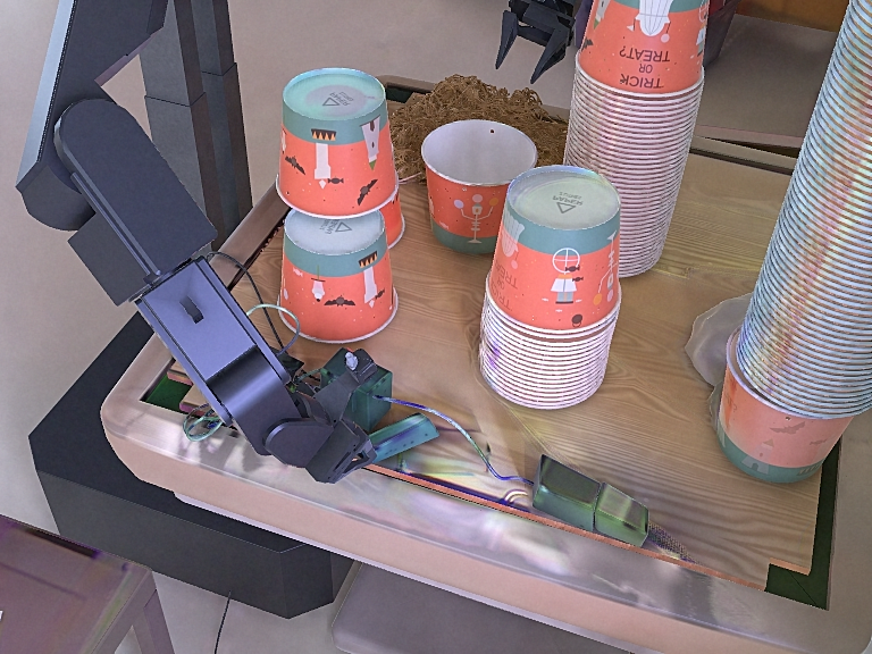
What is the longest measurement of the dark green adapter seen at x=553, y=497, in m?
Answer: 0.14 meters
What is the longest measurement of the orange paper cup seen at x=345, y=141, in m?
Answer: 0.20 meters
What's the dark green adapter seen at x=553, y=497's width, in m?
Answer: 0.05 meters
